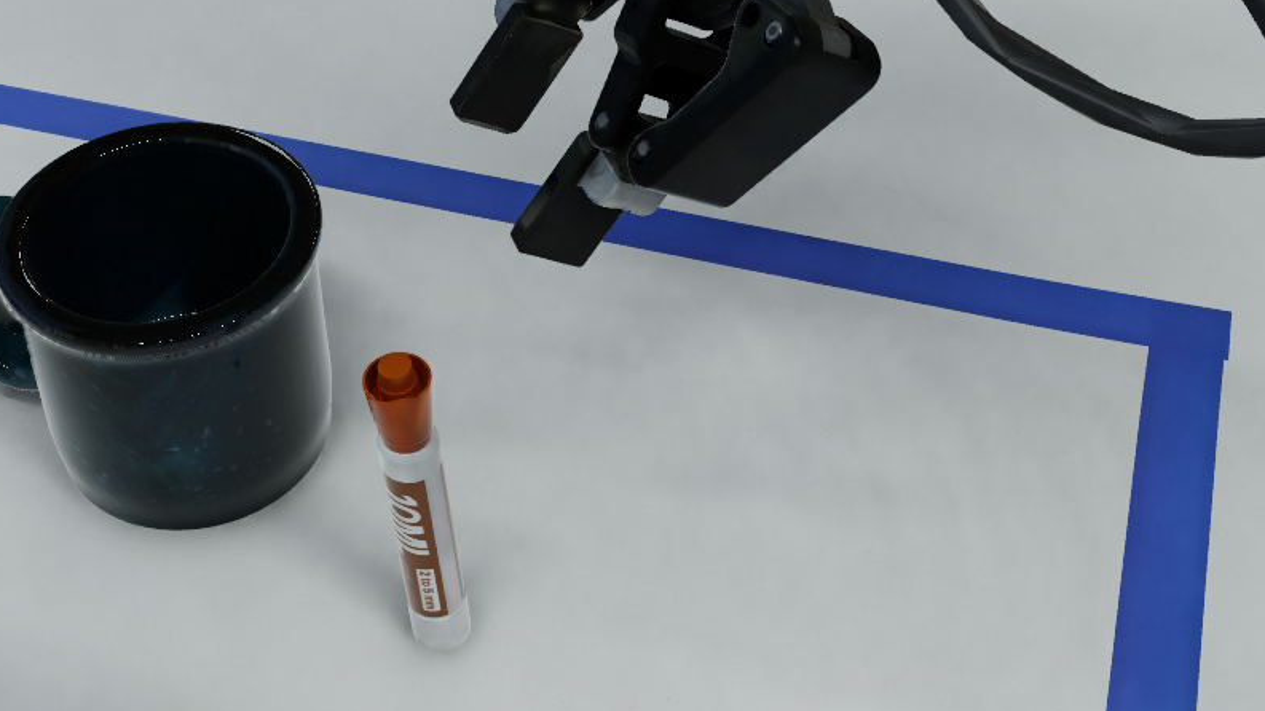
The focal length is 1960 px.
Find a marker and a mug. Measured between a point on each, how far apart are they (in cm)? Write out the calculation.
Marker: at (412, 526), depth ≈ 55.0 cm
Mug: at (165, 233), depth ≈ 67.2 cm
Offset across the image ≈ 10.9 cm
Depth offset = 67.2 - 55.0 = 12.2 cm
Straight-line distance = √(offset across the image² + depth offset²) = √(10.9² + 12.2²) = 16.4 cm
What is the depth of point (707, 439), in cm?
64.7
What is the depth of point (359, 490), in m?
0.642
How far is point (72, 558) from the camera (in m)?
0.630
